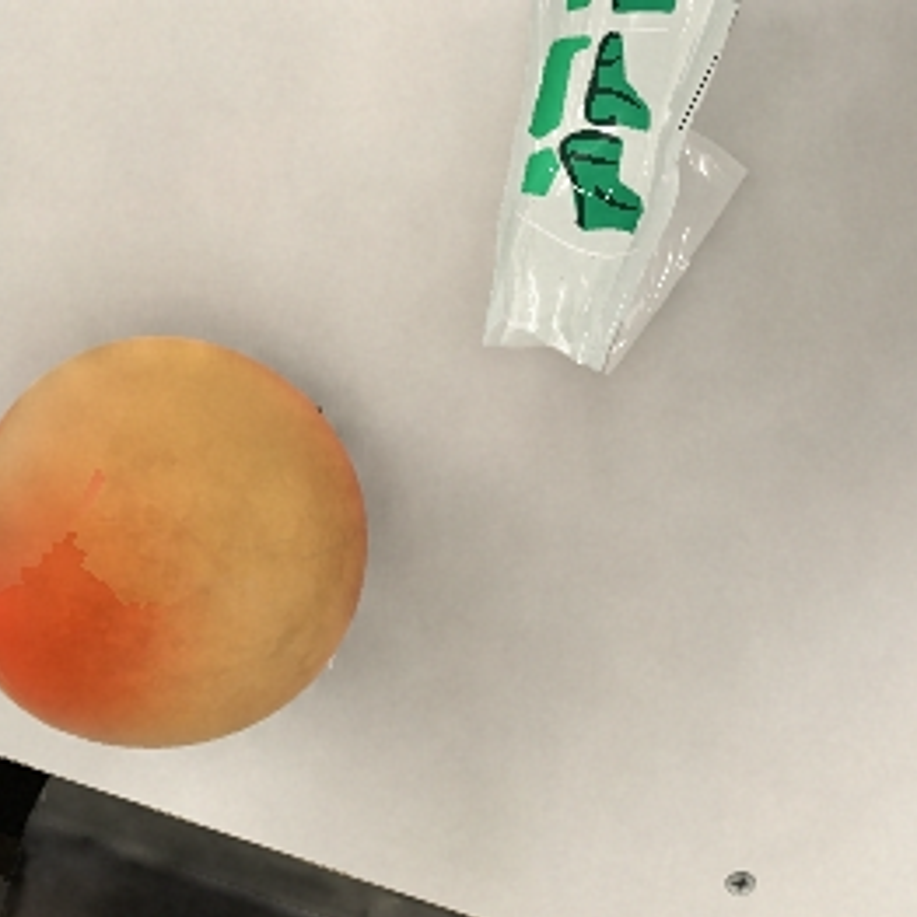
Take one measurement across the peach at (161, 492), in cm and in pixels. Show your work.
Actual size ≈ 7.0 cm
Endpoints: (161, 336), (161, 748)
Size in pixels = 748 − 336 = 412 px
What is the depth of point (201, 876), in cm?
91.7
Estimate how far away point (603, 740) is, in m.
0.30
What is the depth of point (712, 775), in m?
0.30
